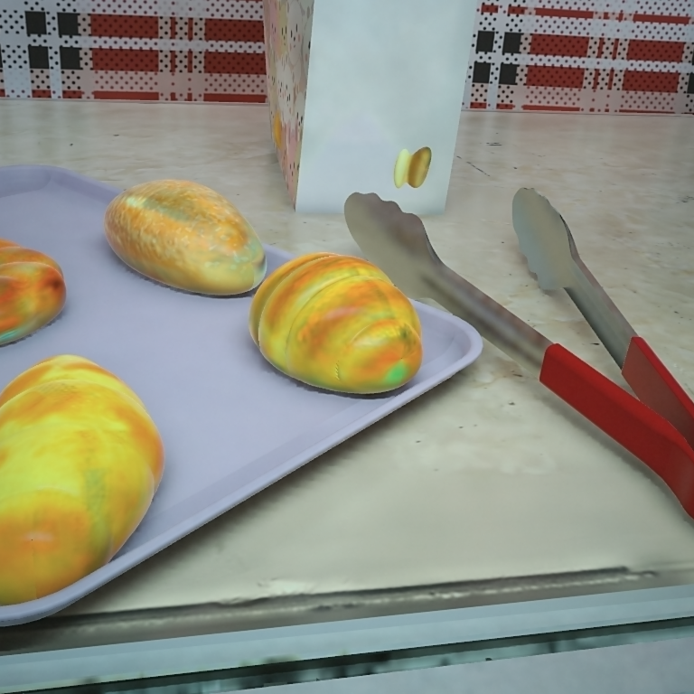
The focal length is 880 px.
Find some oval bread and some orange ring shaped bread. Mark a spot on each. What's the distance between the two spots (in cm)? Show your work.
Oval bread: pixel (194, 217), depth ~ 44.8 cm
Orange ring shaped bread: pixel (12, 279), depth ~ 40.5 cm
Difference in the image plane ~ 8.4 cm
Depth difference = 44.8 - 40.5 = 4.3 cm
Total distance = sqrt(difference in the image plane**2 + depth difference**2) = sqrt(8.4**2 + 4.3**2) = 9.4 cm
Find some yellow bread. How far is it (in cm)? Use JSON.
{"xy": [60, 468], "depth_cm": 26.1}
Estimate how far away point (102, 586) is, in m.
0.269
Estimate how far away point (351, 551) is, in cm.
29.1
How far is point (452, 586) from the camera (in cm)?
27.9
